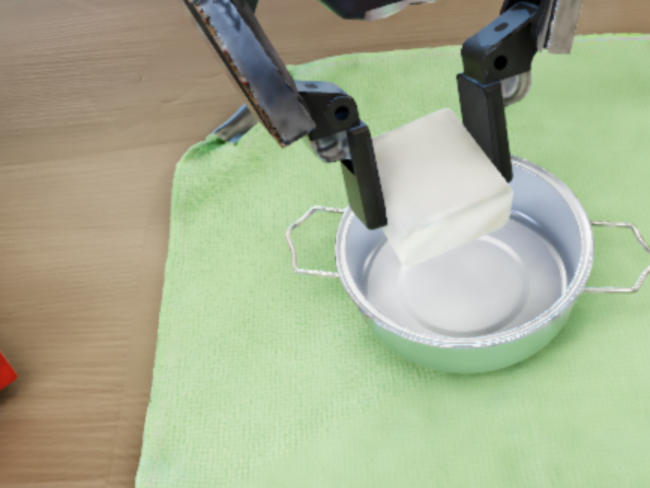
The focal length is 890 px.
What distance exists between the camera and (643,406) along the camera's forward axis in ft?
1.08

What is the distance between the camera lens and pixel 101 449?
1.143ft

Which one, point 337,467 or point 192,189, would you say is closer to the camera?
point 337,467

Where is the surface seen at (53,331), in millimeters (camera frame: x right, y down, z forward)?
(-119, 38, 387)

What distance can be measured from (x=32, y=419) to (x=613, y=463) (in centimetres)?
22.4

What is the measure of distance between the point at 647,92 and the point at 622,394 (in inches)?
6.55

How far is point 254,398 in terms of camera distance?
1.152 ft

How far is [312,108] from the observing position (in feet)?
0.93

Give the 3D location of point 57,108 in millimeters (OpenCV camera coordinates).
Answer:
(-148, -75, 482)

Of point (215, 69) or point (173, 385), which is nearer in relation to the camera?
point (173, 385)

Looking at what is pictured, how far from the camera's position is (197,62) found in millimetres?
493

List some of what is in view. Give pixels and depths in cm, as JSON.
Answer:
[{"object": "white charger", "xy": [442, 165], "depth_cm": 30.9}, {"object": "silver pot", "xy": [508, 320], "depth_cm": 35.7}]

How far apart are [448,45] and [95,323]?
0.759 ft

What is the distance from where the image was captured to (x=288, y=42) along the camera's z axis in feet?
1.62

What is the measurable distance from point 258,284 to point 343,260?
5.1 cm

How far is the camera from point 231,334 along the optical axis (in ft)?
1.22

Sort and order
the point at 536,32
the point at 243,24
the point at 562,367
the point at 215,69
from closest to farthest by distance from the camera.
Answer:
the point at 243,24
the point at 536,32
the point at 562,367
the point at 215,69

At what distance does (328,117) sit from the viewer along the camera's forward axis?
11.17 inches
